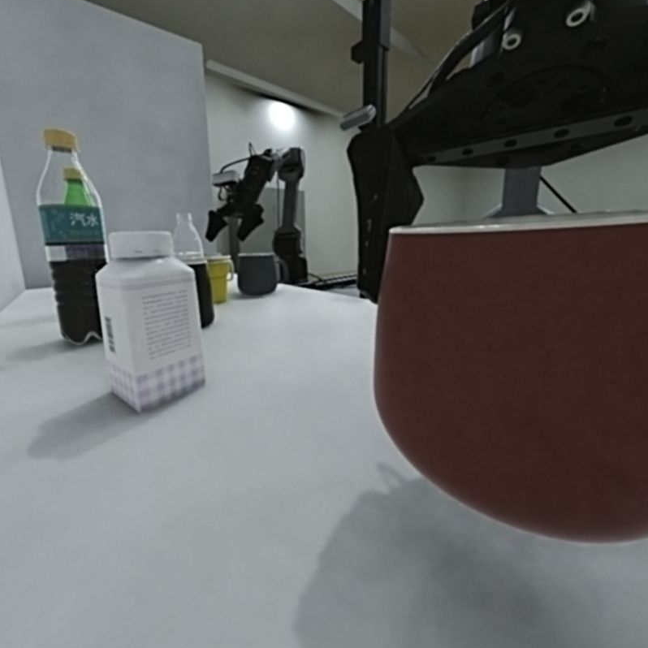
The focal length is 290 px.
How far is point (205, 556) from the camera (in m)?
0.11
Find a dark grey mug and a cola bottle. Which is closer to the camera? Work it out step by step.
Dark grey mug: pixel (265, 278), depth ≈ 60.4 cm
Cola bottle: pixel (78, 306), depth ≈ 33.3 cm
Depths: 33.3 < 60.4
Answer: cola bottle
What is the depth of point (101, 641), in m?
0.09
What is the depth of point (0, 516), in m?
0.13
